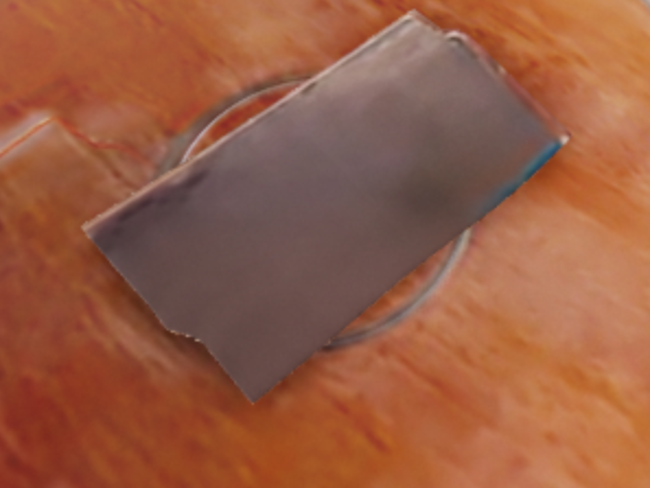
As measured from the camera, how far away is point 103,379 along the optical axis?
0.14 m

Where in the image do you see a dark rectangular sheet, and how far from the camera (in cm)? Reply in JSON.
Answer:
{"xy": [405, 169], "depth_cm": 13.9}

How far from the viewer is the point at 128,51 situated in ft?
0.57

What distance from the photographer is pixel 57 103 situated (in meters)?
0.17

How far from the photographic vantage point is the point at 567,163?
135mm

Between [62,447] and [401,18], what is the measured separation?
5.87 inches

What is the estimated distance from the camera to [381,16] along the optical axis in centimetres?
16.6

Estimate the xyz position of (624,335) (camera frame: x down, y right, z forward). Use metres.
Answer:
(0.024, 0.079, 0.114)

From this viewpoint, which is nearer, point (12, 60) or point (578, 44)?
point (578, 44)

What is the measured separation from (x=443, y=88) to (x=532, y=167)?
0.04 meters

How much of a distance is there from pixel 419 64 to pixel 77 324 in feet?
0.38

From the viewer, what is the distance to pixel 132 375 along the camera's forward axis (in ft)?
0.45

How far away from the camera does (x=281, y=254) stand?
136mm

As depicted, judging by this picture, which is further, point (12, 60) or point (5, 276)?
point (12, 60)

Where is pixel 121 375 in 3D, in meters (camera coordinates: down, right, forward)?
(0.032, -0.044, 0.138)

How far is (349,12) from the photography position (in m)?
0.17

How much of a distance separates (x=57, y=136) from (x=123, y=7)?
0.157 ft
